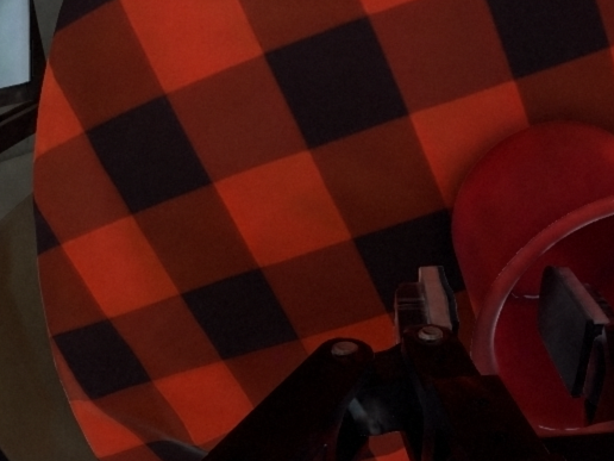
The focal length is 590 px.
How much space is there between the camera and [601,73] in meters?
0.19

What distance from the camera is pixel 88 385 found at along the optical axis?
28.3 cm

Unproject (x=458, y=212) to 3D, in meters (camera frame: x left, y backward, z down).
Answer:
(-0.056, -0.212, -0.006)

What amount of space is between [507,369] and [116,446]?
229mm

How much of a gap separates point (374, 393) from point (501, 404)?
31mm

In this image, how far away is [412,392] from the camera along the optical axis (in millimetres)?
118

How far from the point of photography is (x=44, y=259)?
0.838 ft

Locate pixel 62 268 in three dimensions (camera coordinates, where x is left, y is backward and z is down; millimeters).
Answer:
(113, -256, 19)

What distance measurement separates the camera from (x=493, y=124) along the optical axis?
0.21 metres

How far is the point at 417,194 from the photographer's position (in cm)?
22.4

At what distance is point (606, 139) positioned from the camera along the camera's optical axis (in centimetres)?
18.4

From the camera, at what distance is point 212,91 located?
0.21 metres

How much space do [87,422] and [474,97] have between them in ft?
0.86

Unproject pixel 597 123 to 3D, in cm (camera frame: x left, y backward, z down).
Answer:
(-11.1, -20.3, -4.0)

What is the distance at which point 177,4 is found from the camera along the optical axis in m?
0.20
